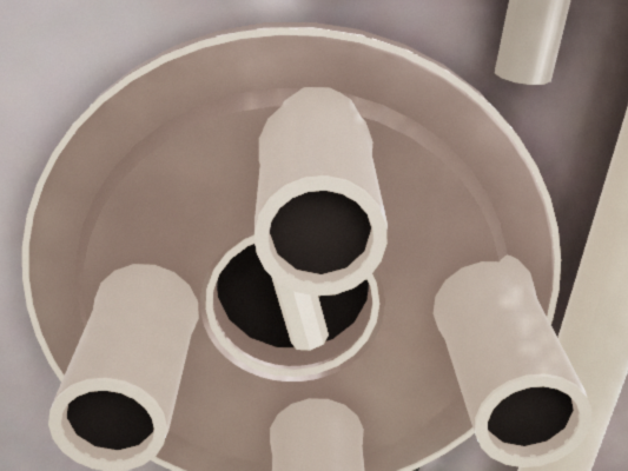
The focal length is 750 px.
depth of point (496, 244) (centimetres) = 13
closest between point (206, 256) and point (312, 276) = point (312, 276)
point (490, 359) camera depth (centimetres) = 11
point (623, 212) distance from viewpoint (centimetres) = 12
